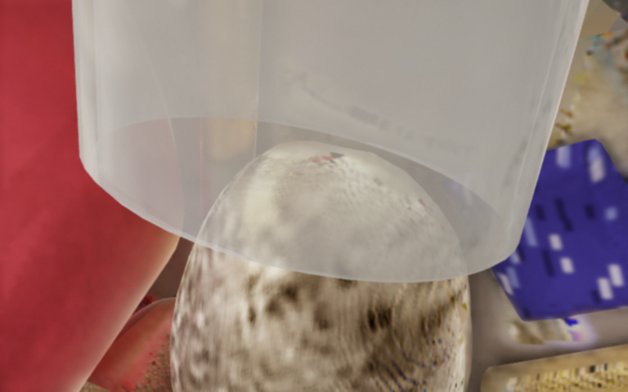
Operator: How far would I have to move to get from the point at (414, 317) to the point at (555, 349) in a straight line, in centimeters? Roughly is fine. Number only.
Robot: 5
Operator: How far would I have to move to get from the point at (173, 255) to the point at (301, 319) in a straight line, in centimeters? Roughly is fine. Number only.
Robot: 9
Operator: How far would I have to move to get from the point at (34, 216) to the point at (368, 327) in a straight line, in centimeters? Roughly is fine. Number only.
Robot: 6
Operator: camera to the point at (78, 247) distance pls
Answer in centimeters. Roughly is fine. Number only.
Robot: 12
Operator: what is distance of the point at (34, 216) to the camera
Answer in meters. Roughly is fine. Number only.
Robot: 0.11
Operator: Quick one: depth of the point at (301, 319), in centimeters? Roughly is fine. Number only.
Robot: 12
